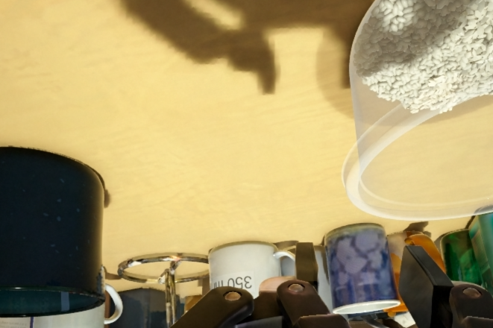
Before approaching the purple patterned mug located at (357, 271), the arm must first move 5.2 cm to the right and 12.9 cm down.
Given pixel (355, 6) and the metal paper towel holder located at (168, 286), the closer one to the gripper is pixel (355, 6).
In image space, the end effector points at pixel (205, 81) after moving up.
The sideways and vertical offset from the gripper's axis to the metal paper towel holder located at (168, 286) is 18.9 cm to the left and 19.6 cm down.
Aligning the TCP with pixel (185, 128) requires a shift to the left.
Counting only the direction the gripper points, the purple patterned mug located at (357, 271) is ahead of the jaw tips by 26.3 cm.
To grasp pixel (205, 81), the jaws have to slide left.
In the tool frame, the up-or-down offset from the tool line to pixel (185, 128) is 4.3 cm up.
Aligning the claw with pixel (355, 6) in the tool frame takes 0.3 cm to the right and 10.4 cm up.
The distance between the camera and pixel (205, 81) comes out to 22.4 cm.
